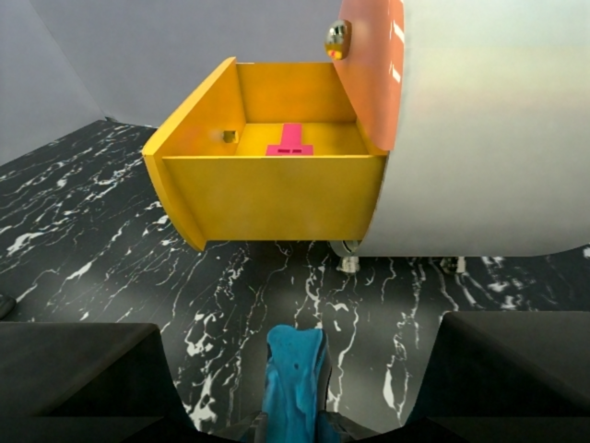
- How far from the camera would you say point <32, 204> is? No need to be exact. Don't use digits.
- thirty-five centimetres
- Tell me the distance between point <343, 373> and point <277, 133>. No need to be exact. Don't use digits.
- twenty-eight centimetres
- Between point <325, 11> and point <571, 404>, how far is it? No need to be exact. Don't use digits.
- forty-five centimetres
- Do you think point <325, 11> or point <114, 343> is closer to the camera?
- point <114, 343>
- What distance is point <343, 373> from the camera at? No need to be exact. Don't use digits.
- twenty centimetres
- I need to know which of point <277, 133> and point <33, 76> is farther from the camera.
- point <33, 76>
